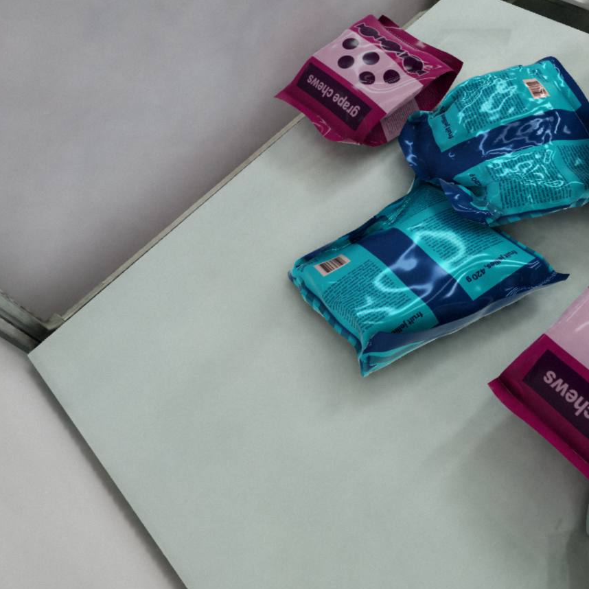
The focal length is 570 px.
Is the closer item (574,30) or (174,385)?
(174,385)

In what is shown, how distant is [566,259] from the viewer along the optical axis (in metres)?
0.529

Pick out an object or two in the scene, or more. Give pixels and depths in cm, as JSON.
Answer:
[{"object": "blue candy bag", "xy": [487, 129], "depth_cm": 55.9}]

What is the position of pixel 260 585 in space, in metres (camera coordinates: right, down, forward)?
(-0.027, 0.230, 0.461)

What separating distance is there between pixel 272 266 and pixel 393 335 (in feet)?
0.593

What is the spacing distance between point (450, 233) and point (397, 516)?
0.252 meters

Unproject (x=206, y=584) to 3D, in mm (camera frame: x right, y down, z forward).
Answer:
(-70, 234, 471)

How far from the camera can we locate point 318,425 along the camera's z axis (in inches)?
20.09

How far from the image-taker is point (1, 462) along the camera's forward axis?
15.66 inches

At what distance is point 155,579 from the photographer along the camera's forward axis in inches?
18.49

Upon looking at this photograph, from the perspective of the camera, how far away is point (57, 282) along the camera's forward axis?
64.6 centimetres

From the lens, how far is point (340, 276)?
20.75 inches

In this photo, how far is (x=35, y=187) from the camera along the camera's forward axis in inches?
21.92

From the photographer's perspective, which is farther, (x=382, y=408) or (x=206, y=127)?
(x=206, y=127)

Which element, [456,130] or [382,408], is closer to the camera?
[382,408]

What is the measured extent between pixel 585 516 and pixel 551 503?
0.079 ft

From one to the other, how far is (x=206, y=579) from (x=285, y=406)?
15.2cm

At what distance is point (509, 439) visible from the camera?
1.538 feet
